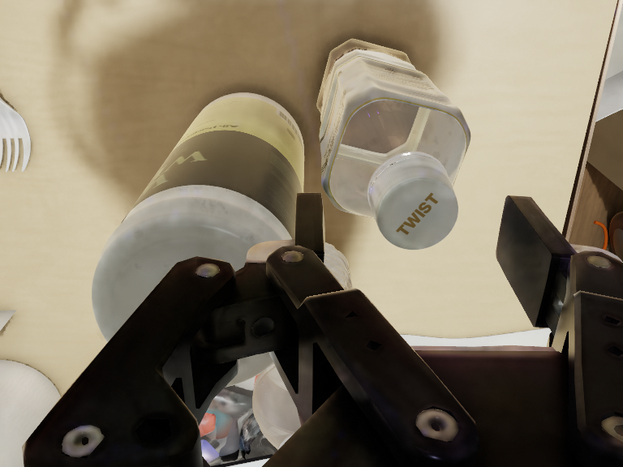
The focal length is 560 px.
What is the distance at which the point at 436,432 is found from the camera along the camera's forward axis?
0.07 meters

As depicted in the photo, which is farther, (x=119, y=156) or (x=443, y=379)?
(x=119, y=156)

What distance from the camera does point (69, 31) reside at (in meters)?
0.38

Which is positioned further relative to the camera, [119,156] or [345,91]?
[119,156]

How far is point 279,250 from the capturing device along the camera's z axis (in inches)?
5.02

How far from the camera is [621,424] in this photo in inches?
3.08

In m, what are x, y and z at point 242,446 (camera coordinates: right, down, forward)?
(-0.065, 0.198, 0.525)

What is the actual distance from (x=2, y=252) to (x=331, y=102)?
309 millimetres

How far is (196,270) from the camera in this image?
0.12 m

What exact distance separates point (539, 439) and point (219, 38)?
0.35 metres

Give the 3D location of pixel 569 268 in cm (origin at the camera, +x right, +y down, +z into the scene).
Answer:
(5.7, 0.8, 12.5)

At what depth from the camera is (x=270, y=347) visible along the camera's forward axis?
0.419ft

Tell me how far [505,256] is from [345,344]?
0.297ft

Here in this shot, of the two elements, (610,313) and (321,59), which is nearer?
(610,313)

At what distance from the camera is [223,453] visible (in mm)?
522

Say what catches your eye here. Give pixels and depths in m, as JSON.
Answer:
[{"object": "wipes canister", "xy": [259, 146], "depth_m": 0.295}, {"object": "clear bottle", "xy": [361, 83], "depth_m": 0.257}, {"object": "white plastic fork", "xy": [19, 127], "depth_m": 0.406}]

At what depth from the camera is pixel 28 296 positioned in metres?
0.47
